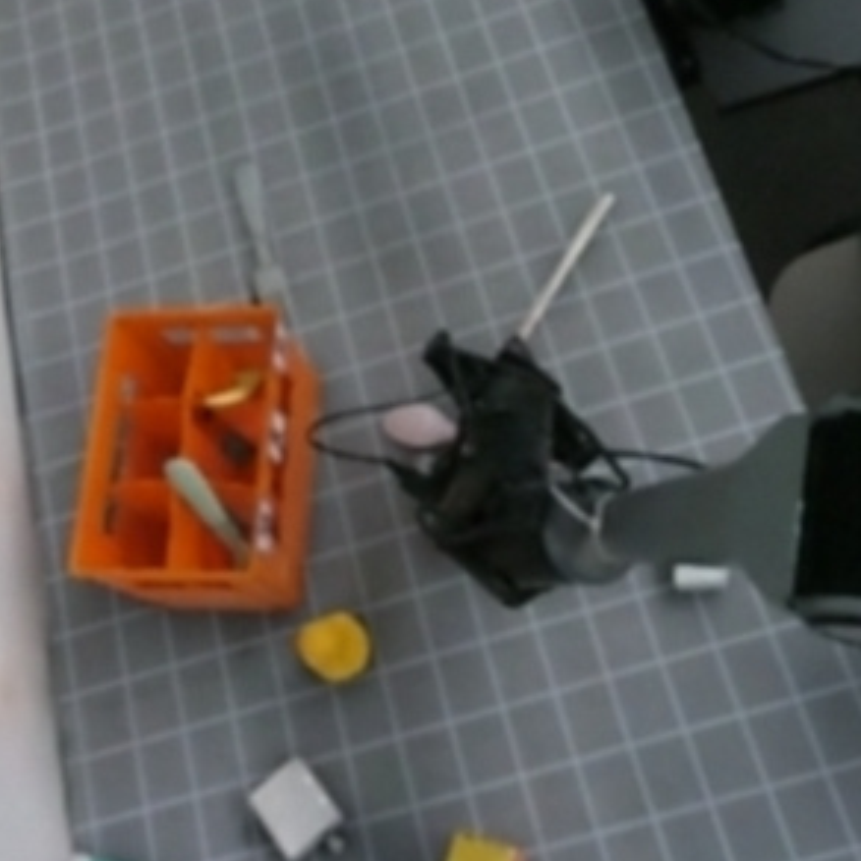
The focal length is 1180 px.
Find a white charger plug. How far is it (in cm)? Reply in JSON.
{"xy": [302, 803], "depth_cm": 81.2}
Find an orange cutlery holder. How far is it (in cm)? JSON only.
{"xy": [151, 523], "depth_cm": 93.6}
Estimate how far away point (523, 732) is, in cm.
82.5
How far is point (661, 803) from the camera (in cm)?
79.0
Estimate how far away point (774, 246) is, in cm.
175.2
